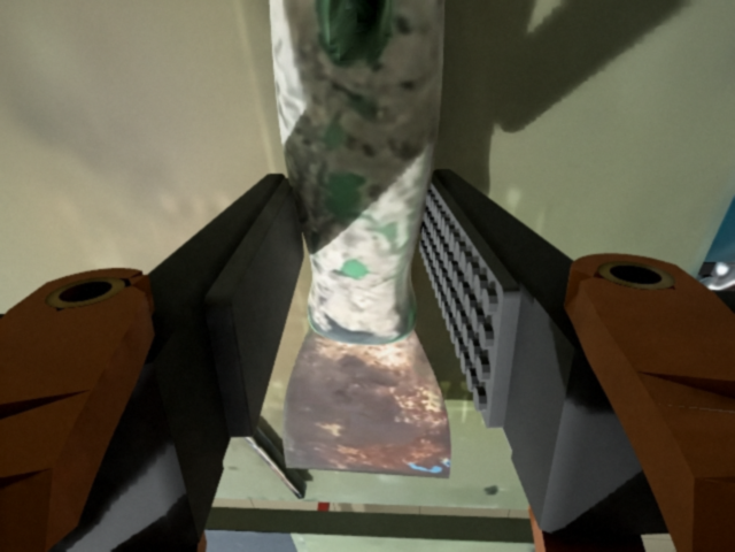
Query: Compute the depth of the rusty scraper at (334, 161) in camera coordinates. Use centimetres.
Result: 8.7 cm
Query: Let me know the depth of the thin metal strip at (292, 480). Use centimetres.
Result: 25.5 cm
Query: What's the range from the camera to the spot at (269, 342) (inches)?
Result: 2.7 in
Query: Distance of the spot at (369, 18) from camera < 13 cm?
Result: Yes
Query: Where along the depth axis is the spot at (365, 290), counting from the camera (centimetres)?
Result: 11.3 cm
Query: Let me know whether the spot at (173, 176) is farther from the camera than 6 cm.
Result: Yes
